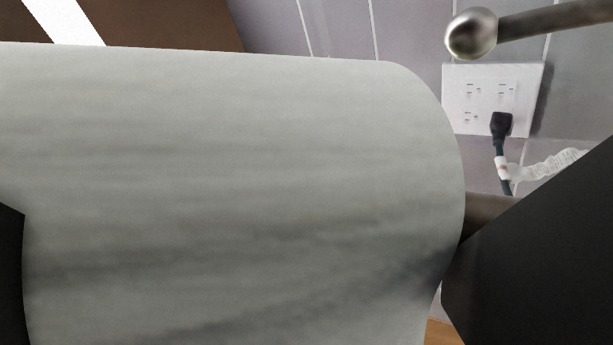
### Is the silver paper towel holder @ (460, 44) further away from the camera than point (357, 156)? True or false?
true

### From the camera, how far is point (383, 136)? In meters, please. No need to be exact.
About 0.07 m from the camera.

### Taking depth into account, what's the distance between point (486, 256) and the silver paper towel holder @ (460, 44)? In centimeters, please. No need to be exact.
Estimated: 9 cm.

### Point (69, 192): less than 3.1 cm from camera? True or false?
false

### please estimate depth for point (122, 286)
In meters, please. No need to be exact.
Approximately 0.06 m.

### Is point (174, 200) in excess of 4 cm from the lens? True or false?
true

